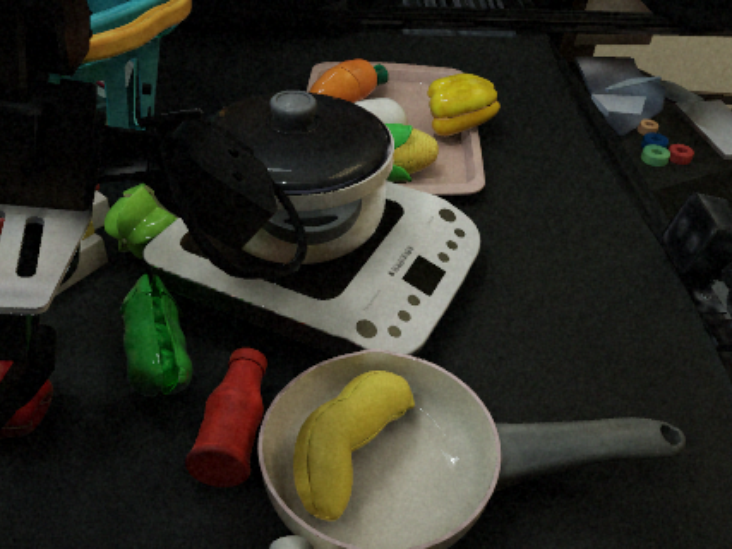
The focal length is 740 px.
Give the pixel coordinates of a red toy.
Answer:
(230, 438)

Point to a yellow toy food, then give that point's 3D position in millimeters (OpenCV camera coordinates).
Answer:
(328, 472), at (-17, 92, 341)

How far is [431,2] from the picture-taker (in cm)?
89.1

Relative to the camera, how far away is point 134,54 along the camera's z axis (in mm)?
530

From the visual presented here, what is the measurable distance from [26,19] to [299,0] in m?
0.552

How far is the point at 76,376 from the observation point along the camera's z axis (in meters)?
0.421

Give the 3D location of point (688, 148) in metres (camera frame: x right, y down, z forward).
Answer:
(0.463, -0.181, 1.052)

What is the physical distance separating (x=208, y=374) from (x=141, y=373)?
44 mm

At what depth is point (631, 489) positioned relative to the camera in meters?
0.378

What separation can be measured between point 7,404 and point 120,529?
81 millimetres

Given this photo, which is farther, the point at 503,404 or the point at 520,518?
the point at 503,404

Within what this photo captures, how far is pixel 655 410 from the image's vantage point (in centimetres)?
41.8

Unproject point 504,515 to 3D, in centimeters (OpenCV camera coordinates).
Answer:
(6.9, 11.9, 36.4)

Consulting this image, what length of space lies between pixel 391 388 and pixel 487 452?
0.189 ft

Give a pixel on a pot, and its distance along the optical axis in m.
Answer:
(342, 218), 0.403 m

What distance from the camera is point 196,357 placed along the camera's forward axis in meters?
0.435

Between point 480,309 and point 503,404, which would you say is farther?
point 480,309

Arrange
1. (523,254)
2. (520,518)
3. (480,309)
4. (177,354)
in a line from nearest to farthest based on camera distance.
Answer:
(520,518), (177,354), (480,309), (523,254)

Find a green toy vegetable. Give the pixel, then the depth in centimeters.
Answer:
(180,362), 39.7 centimeters

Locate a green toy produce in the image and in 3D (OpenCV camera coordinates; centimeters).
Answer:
(131, 215), at (-15.1, -3.8, 47.6)

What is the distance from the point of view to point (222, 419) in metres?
0.366

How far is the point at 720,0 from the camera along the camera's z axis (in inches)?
32.82
